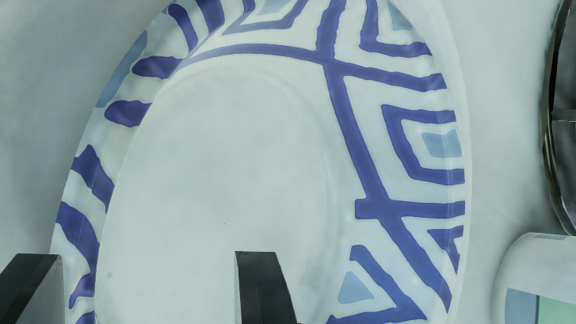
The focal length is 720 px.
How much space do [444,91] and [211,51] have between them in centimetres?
7.8

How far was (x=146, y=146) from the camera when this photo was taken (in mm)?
192

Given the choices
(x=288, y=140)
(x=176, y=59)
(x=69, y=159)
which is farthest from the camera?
(x=288, y=140)

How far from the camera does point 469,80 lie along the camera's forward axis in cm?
31.3

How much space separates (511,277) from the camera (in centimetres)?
34.2

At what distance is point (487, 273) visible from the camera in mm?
342

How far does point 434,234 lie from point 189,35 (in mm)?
122

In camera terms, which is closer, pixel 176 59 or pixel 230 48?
pixel 176 59

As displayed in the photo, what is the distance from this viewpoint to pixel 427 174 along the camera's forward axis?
0.238 meters

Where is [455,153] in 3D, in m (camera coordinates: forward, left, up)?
(0.236, -0.053, 0.003)

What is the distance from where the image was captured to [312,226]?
24.5 centimetres

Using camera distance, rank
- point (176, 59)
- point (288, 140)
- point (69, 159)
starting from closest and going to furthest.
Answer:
1. point (176, 59)
2. point (69, 159)
3. point (288, 140)

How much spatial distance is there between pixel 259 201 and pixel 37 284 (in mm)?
124

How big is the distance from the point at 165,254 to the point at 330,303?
6.8 centimetres

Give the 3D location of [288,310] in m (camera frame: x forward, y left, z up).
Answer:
(0.098, 0.000, -0.020)

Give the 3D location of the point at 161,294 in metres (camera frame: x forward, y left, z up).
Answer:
(0.202, 0.036, -0.037)

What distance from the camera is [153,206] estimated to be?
196mm

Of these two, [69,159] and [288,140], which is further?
[288,140]

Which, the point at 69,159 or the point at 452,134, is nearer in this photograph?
the point at 69,159

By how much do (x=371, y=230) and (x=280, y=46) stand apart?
75 mm

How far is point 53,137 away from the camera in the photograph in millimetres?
173

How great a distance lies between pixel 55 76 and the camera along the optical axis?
0.560ft

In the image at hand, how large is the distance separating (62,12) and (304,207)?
0.351 feet
